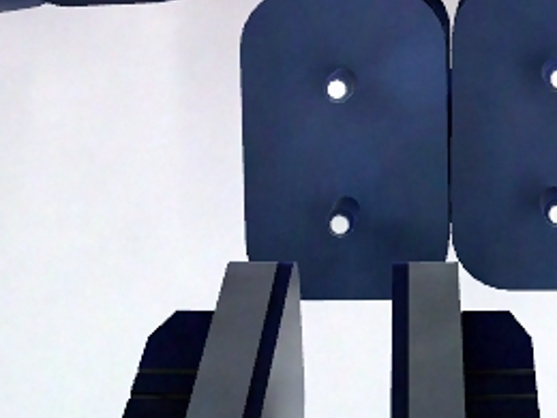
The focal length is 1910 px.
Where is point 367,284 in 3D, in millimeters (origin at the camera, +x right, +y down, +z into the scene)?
(10, 9, 224)

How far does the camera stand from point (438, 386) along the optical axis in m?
0.17

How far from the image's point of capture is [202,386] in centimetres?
17.3

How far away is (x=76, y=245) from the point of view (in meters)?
0.28

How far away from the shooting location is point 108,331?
277 millimetres

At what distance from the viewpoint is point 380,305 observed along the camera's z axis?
273 millimetres

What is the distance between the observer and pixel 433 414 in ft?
0.55

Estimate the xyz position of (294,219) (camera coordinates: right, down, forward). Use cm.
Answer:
(0.2, 0.1, 22.4)

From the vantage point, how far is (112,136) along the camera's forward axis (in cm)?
27.3

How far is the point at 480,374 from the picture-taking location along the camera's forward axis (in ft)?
0.59

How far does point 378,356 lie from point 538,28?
7.2cm

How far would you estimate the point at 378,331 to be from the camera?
0.27 metres

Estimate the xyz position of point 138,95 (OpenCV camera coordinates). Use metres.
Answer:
(-0.020, -0.016, 0.272)
